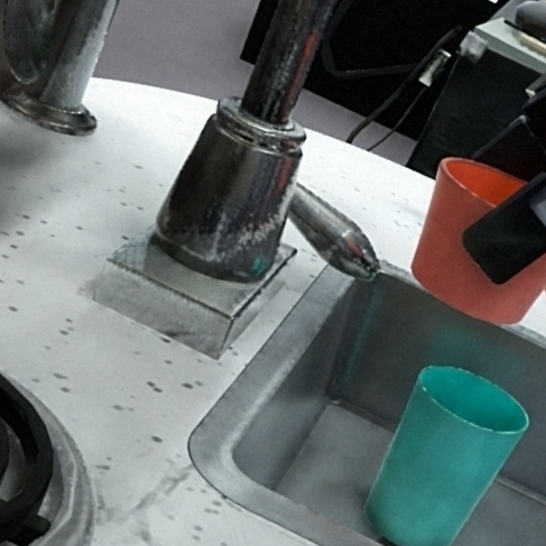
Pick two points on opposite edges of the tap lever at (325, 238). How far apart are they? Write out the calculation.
True span ~ 1.9 cm
Opposite edges: (314, 250), (347, 217)
Span in pixels = sqrt((347 - 314)**2 + (250 - 217)**2) = 47 px
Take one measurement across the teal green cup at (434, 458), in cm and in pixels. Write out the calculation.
True span ~ 4.3 cm
Opposite edges: (392, 441), (490, 482)
Span in pixels = sqrt((490 - 392)**2 + (482 - 441)**2) = 106 px
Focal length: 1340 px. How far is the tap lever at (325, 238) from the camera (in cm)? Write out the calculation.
Depth = focal length * true span / span in pixels = 1340 * 1.9 / 47 = 54.2 cm
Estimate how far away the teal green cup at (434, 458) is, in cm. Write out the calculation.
Depth = focal length * true span / span in pixels = 1340 * 4.3 / 106 = 54.4 cm
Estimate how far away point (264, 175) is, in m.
0.48
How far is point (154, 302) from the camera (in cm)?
47.4
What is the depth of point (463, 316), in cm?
61.4
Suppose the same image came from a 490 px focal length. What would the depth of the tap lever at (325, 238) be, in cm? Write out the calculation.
Depth = focal length * true span / span in pixels = 490 * 1.9 / 47 = 19.8 cm
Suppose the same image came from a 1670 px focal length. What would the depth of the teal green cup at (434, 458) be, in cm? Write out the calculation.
Depth = focal length * true span / span in pixels = 1670 * 4.3 / 106 = 67.7 cm
